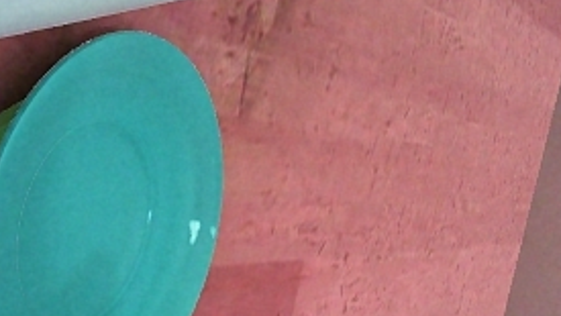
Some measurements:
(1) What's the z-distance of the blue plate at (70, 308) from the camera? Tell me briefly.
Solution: 10.2 inches from the camera.
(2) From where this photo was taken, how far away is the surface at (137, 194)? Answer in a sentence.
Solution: Its depth is about 10.9 inches.
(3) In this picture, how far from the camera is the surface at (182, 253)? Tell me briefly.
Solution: Around 11.6 inches.
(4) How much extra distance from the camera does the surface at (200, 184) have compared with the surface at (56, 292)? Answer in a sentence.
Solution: The surface at (200, 184) is 1.7 inches farther back.
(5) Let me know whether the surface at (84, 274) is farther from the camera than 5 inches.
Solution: yep
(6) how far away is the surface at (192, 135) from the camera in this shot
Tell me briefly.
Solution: 11.3 inches or so.
